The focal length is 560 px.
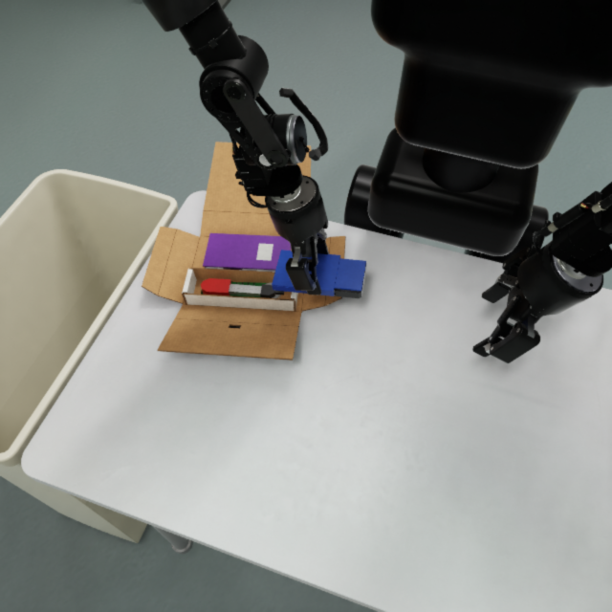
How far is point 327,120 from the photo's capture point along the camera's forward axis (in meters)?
2.393

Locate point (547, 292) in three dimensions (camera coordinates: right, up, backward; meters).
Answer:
(0.267, 0.015, -0.619)

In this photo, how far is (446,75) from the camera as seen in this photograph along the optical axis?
718 mm

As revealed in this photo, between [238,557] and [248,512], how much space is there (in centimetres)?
5.7

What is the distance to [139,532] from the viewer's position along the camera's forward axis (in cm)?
143.0

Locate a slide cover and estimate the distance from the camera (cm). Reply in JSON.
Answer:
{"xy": [335, 271], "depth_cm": 87.4}

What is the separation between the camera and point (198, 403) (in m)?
0.858

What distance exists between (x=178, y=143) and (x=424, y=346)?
1.759 meters

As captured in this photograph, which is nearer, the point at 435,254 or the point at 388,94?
the point at 435,254

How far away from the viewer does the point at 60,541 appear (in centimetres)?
146.0

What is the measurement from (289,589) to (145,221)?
0.953 meters

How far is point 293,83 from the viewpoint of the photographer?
8.339ft

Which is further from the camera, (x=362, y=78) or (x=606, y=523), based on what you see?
(x=362, y=78)

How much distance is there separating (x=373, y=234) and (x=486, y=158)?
279 mm

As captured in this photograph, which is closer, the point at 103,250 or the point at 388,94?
the point at 103,250

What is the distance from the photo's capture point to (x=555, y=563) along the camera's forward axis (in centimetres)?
72.2

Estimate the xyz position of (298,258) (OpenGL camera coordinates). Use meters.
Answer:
(-0.010, 0.065, -0.773)

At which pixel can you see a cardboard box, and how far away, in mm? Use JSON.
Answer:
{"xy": [206, 273], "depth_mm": 969}

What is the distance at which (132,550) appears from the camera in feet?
4.741
